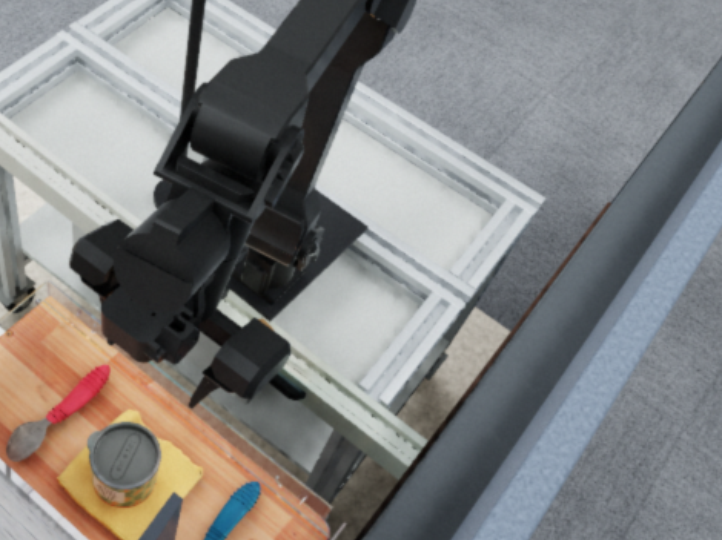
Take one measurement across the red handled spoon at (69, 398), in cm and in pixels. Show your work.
Physical span ~ 13.4 cm
Endpoints: (7, 456), (106, 365)
Span in pixels = sqrt((106 - 7)**2 + (456 - 365)**2) = 134 px
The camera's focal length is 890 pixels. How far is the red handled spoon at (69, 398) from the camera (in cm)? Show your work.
Distance = focal length * physical span / span in pixels = 890 * 13.4 / 134 = 89.0 cm
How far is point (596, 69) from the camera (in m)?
2.169
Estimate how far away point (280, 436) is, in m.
1.308
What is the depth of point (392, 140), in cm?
124.1
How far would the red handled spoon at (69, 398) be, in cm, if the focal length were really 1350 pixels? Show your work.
Distance = focal length * physical span / span in pixels = 1350 * 13.4 / 134 = 135.0 cm
